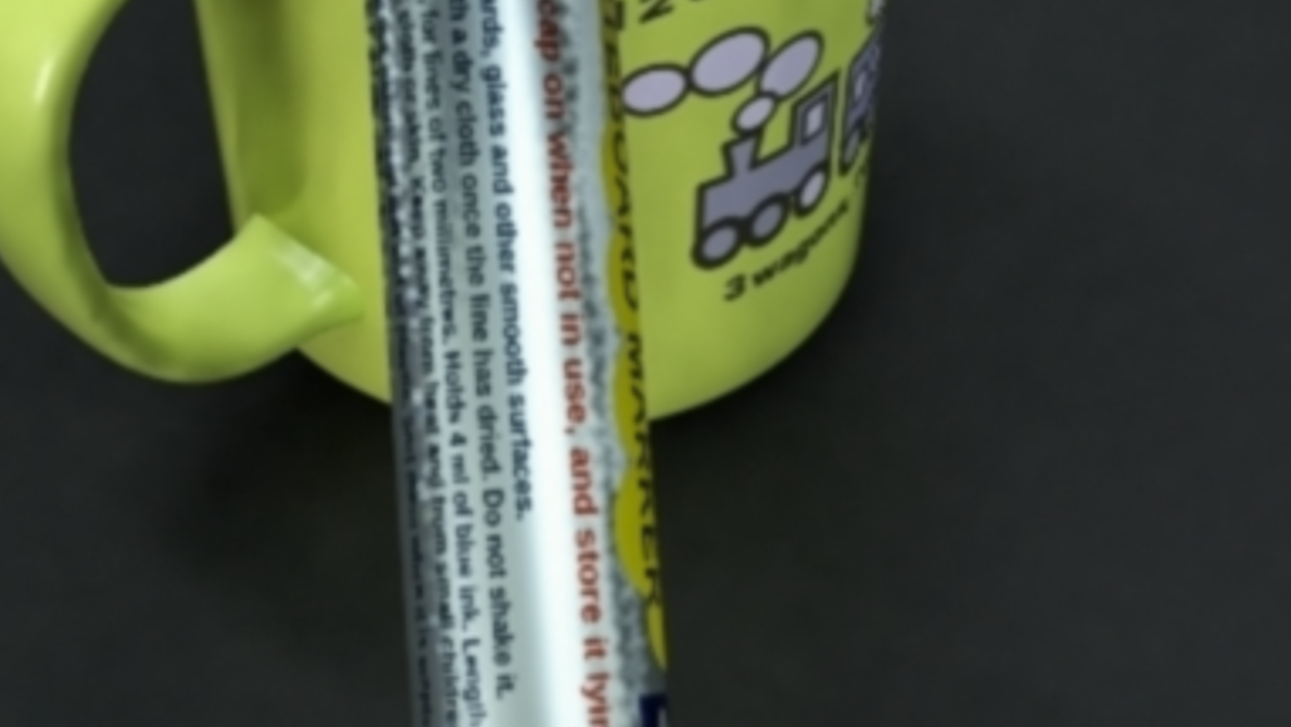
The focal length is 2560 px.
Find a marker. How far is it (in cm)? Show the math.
Position in the image: (505, 89)
Endpoints: (388, 383), (641, 366)
Span in the image = sqrt((641 - 388)**2 + (383 - 366)**2) = 254 px
Real span ~ 1.8 cm
Distance from the camera = focal length * real span / span in the image = 2560 * 1.8 / 254 = 18.1 cm
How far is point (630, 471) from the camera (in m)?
0.18
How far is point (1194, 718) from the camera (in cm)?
29.2
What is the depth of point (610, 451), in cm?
17.8
